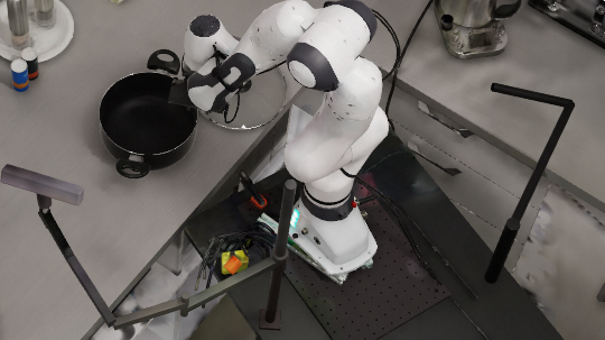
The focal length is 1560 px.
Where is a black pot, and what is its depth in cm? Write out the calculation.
Position in the image: (133, 117)
Opposite edges: (130, 74), (166, 168)
Size in the image = sqrt((166 - 130)^2 + (168 - 74)^2) = 101 px
Actual size: about 25.8 cm
Depth = focal length * actual size / size in the image = 1560 * 25.8 / 101 = 398.5 cm
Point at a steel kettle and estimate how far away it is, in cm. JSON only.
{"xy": [464, 0], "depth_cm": 402.4}
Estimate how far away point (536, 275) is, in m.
4.318
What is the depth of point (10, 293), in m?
3.614
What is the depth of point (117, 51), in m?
4.024
